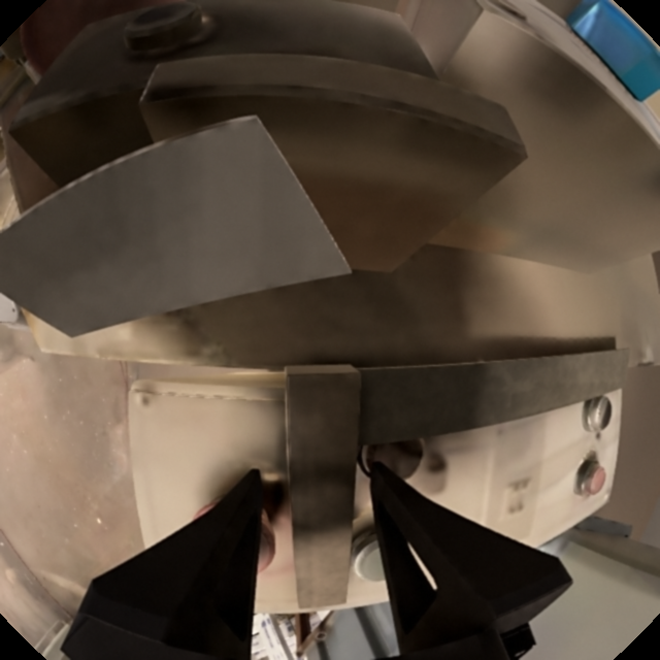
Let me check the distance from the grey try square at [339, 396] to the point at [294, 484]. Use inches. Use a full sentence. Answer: The direct distance between the grey try square at [339, 396] and the point at [294, 484] works out to 1.4 in.
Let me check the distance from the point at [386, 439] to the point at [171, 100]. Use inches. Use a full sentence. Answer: The direct distance between the point at [386, 439] and the point at [171, 100] works out to 4.4 in.
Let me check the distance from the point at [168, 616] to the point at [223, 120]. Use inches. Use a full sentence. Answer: The direct distance between the point at [168, 616] and the point at [223, 120] works out to 2.8 in.
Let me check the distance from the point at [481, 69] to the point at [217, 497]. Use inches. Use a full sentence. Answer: The direct distance between the point at [481, 69] and the point at [217, 497] works out to 6.5 in.
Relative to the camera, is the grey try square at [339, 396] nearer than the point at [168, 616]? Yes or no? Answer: No.
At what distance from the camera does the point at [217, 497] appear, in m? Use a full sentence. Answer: The point at [217, 497] sits 0.112 m from the camera.
